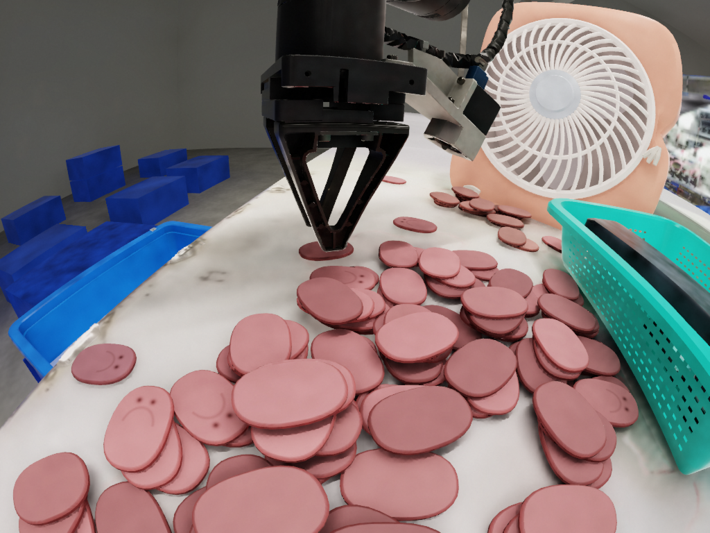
<question>Tell me the distance from the viewpoint to the teal plastic basket located at <621, 305>.</question>
<answer>About 12.1 cm</answer>
<question>Give me the depth of the spot at <574, 159>.</question>
<answer>About 26.3 cm</answer>
<question>How far is the spot at <157, 508> from me, looking through this camera?</question>
<answer>About 6.1 cm</answer>
<question>Tell me the distance between the camera and the spot at <319, 138>.</question>
<answer>About 13.4 cm</answer>
<question>Compare the depth of the spot at <151, 506> and the spot at <453, 105>; which is closer to the camera?</question>
<answer>The spot at <151, 506></answer>
<question>How far into the scene is the spot at <405, 66>, counting from the camera?</question>
<answer>About 11.6 cm</answer>
<question>how far between the teal plastic basket located at <621, 305> and the spot at <157, 508></question>
<answer>About 20.4 cm</answer>
<question>What's the range from the camera to the spot at <456, 373>?</question>
<answer>About 11.0 cm</answer>
